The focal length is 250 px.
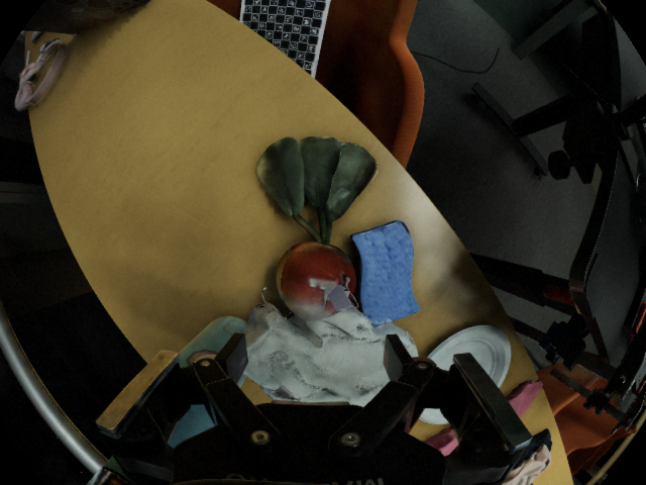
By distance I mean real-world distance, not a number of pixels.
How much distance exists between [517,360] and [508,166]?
1.100 metres

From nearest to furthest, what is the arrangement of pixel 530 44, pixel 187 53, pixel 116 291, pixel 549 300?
pixel 187 53
pixel 116 291
pixel 549 300
pixel 530 44

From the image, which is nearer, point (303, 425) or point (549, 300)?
point (303, 425)

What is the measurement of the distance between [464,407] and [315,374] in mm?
190

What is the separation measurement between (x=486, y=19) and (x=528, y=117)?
34.92 inches

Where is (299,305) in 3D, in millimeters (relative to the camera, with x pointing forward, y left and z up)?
(226, 22, -58)

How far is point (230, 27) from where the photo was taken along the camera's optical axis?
25.8 cm

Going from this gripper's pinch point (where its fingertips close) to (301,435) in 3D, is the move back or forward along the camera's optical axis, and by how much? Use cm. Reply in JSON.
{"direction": "back", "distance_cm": 9.4}

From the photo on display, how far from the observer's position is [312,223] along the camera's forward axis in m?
0.281

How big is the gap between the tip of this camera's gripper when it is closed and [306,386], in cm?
11.5

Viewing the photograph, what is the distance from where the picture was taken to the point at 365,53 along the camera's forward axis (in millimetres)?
420

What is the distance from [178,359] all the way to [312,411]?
2.69 inches

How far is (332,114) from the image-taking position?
271 millimetres

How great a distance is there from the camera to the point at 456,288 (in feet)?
0.946

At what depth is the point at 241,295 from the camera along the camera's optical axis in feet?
0.944

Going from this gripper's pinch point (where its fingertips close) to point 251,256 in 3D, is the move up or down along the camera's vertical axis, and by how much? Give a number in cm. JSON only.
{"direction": "up", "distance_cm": 5.0}

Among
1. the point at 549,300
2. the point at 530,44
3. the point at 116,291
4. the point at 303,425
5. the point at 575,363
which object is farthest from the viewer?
the point at 530,44

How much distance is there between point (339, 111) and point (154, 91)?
0.271 metres

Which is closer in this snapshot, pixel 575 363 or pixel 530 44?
pixel 575 363

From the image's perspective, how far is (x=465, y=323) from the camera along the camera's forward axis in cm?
29.2

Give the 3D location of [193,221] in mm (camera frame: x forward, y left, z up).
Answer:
(281, 158, 25)

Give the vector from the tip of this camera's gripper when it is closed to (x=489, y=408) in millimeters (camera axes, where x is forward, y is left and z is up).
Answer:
(-99, -61, 9)

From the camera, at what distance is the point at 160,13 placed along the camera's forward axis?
0.250m

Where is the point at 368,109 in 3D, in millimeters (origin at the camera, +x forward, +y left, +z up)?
(474, -96, 277)

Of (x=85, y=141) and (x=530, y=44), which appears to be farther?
(x=530, y=44)

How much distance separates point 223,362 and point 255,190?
20.9 cm

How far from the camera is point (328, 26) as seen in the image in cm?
41.2
